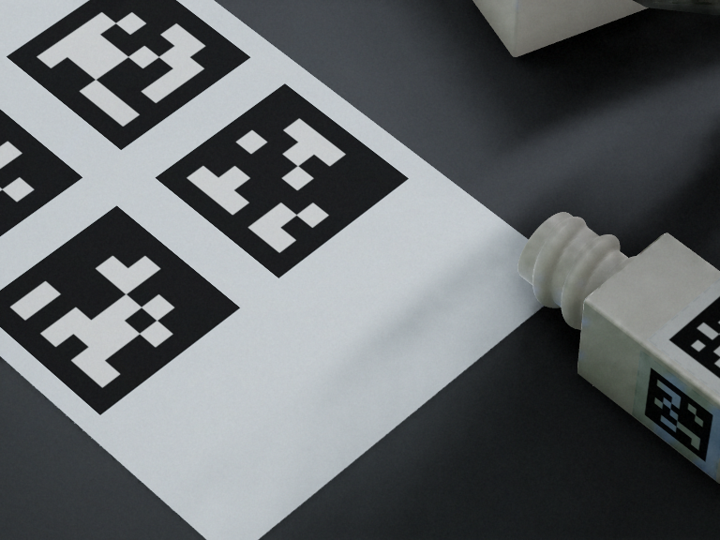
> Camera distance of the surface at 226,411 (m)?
0.676 m
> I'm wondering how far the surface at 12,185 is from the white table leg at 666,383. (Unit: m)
0.182 m
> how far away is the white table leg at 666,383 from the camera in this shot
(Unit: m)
0.653 m
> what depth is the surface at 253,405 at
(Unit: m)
0.677 m
